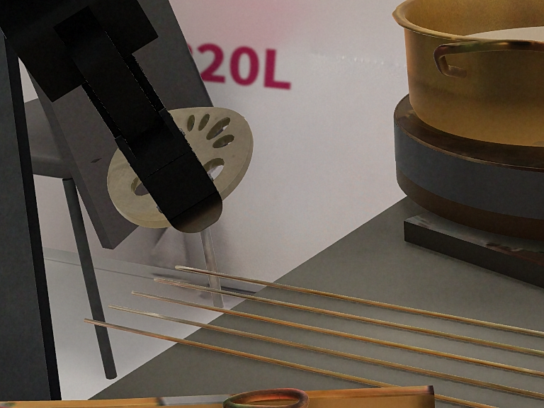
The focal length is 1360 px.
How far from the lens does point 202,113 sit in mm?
706

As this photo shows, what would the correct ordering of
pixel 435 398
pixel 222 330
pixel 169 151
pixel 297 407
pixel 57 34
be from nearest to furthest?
pixel 57 34
pixel 169 151
pixel 297 407
pixel 435 398
pixel 222 330

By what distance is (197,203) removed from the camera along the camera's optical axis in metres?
0.624

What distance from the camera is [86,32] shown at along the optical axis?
0.568 metres

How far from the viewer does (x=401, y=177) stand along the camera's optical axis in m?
1.246

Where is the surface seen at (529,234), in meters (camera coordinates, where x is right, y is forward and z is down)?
(0.211, 1.109, 0.025)

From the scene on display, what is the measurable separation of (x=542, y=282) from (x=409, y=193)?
0.197 metres

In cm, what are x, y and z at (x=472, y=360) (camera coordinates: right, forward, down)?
(14.0, 95.0, 10.9)

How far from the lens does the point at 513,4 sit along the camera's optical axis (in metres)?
1.374

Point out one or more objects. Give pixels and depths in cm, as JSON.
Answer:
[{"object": "brown wooden skewer", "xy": [534, 372], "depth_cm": 92.6}]

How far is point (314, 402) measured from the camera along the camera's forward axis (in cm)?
83.5

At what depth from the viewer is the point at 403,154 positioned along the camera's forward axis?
122.5 cm

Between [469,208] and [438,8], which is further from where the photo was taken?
[438,8]

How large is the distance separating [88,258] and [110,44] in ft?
6.656

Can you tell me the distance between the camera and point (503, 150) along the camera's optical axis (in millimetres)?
1140

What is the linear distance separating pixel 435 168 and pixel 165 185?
58.8 cm

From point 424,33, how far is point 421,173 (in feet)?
0.404

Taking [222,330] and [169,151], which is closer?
[169,151]
